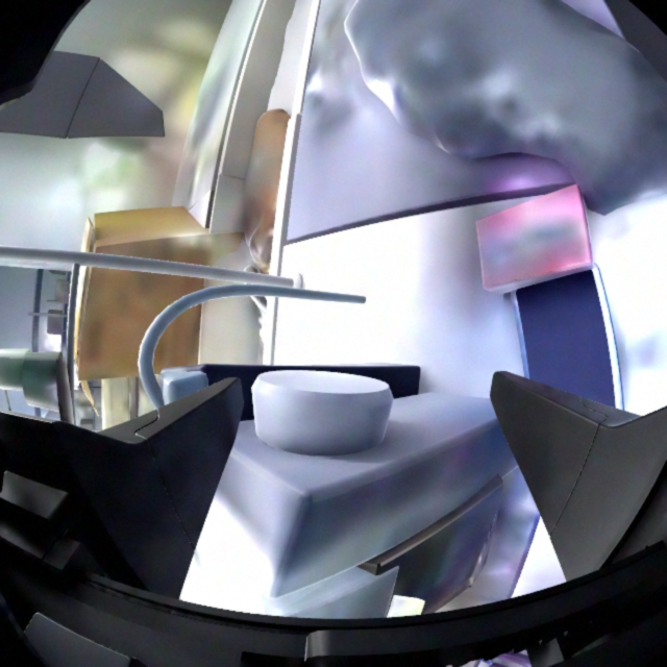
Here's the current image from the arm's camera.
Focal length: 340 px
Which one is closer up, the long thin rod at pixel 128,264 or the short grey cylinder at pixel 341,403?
The short grey cylinder.
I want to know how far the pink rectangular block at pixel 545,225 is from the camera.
19.8 cm.
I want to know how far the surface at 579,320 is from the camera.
19.6 cm.
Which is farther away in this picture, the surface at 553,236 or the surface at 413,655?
The surface at 553,236.
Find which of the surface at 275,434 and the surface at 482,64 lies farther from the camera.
The surface at 482,64.
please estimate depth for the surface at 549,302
21.5 cm.
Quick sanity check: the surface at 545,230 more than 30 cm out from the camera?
Nope.
